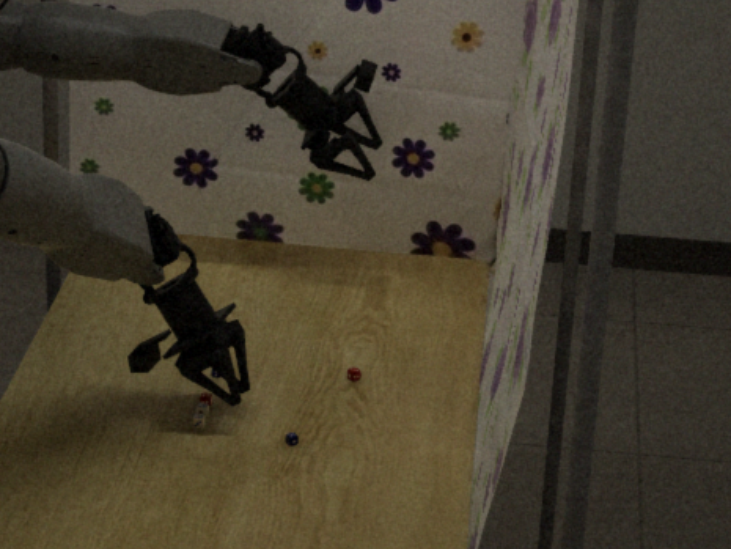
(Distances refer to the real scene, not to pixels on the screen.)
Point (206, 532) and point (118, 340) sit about 0.5 meters from each other.
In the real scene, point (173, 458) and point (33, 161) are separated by 0.4 meters, point to point.
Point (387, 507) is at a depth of 2.6 meters.
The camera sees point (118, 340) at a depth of 2.9 meters.
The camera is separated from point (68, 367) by 2.9 meters.
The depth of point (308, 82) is 3.0 meters.
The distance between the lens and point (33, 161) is 2.4 meters.
